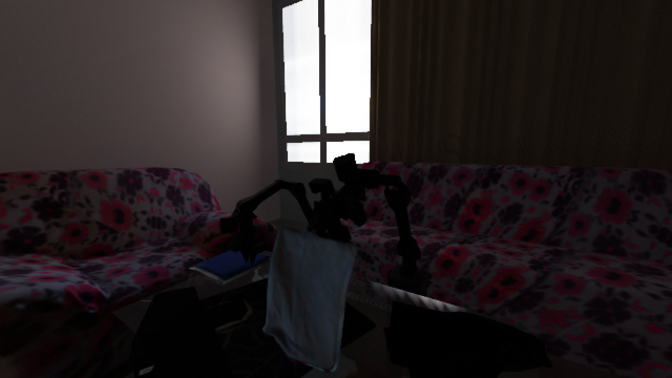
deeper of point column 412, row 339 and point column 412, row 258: point column 412, row 258
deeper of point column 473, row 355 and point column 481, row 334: point column 481, row 334
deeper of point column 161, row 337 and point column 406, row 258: point column 406, row 258
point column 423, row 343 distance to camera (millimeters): 632
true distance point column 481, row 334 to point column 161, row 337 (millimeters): 892
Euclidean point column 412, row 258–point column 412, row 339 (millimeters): 418
